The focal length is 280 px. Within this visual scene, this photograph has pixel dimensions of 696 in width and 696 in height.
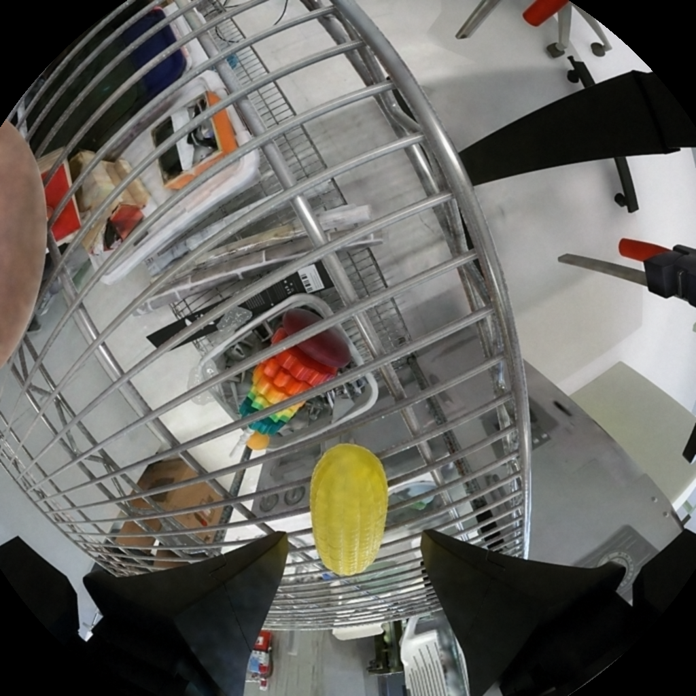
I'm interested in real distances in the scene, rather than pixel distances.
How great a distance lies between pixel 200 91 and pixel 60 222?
13.84 inches

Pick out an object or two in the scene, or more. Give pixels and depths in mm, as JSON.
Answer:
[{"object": "yellow corn toy", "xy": [361, 497], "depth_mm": 87}]

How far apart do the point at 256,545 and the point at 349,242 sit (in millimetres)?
101

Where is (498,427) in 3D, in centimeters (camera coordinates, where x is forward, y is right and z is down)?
(47.1, 28.5, 15.0)

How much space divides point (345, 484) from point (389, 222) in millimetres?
83

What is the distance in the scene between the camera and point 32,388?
107 mm

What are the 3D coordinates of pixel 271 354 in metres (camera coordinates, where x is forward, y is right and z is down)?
(0.090, -0.025, 0.002)

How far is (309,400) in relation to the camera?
2.129 ft

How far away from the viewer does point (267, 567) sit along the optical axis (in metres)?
0.070

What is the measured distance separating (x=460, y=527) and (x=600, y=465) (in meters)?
0.351

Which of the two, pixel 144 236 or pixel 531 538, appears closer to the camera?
pixel 531 538

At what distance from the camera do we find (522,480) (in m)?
0.123

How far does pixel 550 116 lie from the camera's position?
0.650 ft

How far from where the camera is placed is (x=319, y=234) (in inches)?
3.12

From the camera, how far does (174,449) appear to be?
108 mm

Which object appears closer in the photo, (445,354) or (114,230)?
(114,230)

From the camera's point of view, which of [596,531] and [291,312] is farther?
[291,312]

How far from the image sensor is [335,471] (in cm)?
8.8
